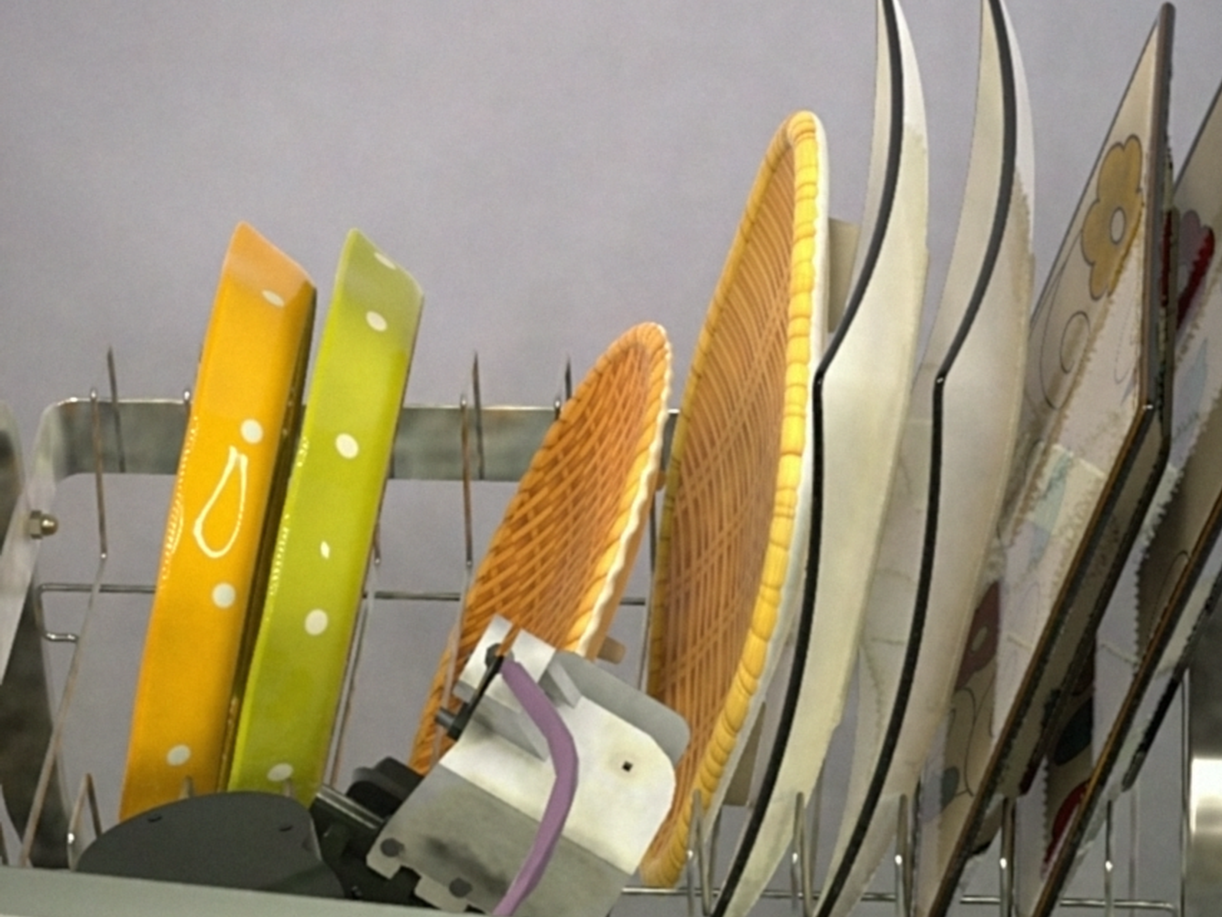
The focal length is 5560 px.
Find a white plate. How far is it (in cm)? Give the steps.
Location: (938, 587)
Opposite edges: (876, 873), (1024, 72)
Apparent size = √((1024 − 876)² + (873 − 72)²) = 815 px
Physical size ≈ 23.2 cm
Distance from the camera = focal length × physical size / apparent size = 5560 × 23.2 / 815 = 158.3 cm
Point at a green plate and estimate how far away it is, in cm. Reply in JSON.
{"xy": [375, 350], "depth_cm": 158.3}
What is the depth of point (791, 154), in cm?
163.1
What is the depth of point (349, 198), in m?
1.890
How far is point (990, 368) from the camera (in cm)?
148.6
